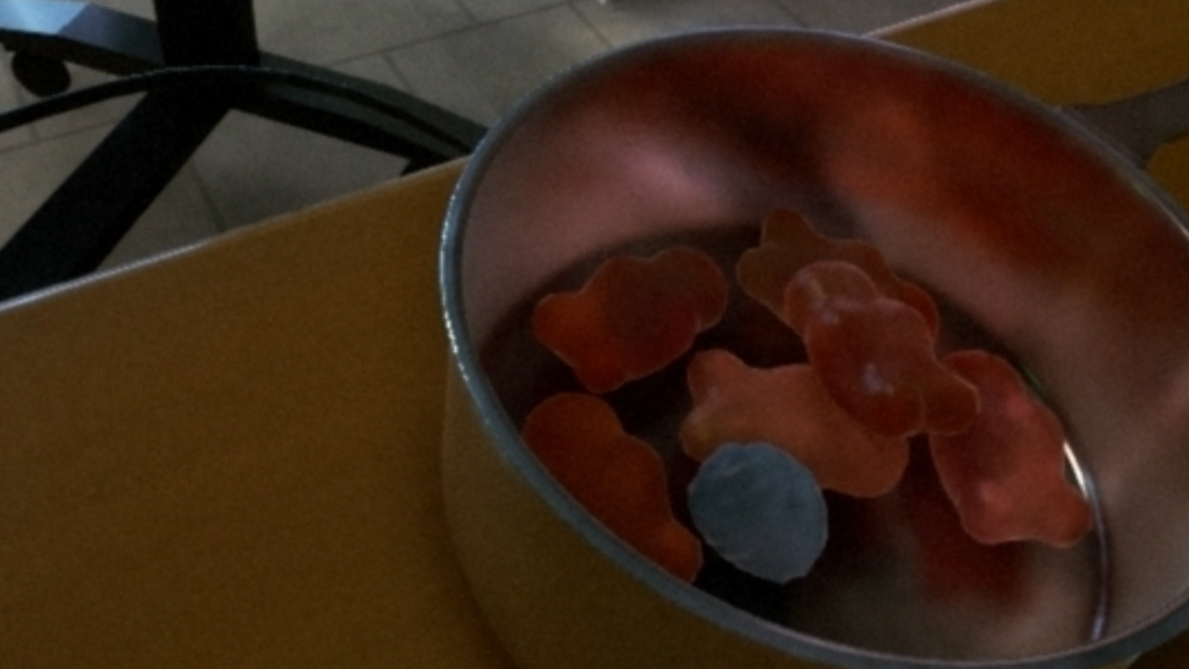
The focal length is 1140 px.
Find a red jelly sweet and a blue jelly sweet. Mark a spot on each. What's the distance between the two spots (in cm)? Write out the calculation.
Red jelly sweet: pixel (855, 324), depth ≈ 11.3 cm
Blue jelly sweet: pixel (778, 496), depth ≈ 10.4 cm
Gap in the image plane ≈ 1.7 cm
Depth gap = 11.3 − 10.4 = 0.9 cm
Straight-line distance = √(gap in the image plane² + depth gap²) = √(1.7² + 0.9²) = 1.9 cm
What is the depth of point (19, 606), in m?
0.105
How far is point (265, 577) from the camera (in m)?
0.109
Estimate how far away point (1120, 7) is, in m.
0.196
